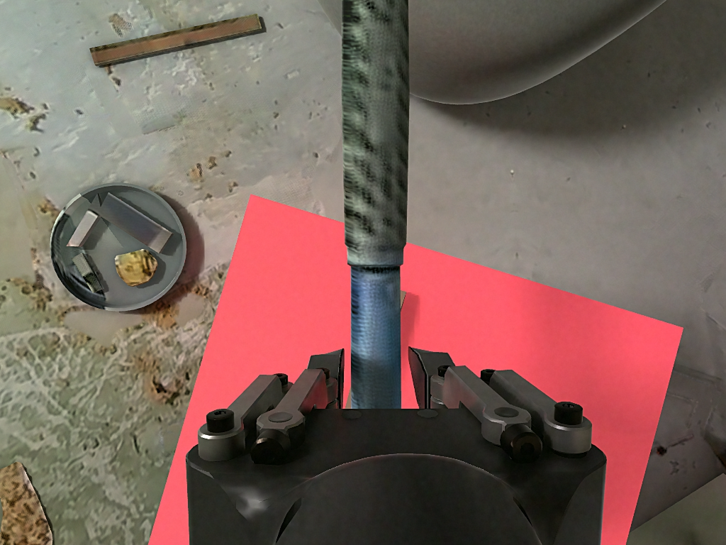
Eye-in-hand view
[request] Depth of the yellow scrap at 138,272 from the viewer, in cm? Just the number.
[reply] 74.5
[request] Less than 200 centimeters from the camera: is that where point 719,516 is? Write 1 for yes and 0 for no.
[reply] 1
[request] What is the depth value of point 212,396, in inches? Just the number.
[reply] 12.8
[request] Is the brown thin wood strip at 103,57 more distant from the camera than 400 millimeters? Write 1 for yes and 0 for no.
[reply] 1
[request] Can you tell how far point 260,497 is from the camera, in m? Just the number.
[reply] 0.104
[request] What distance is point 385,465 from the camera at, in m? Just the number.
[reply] 0.088
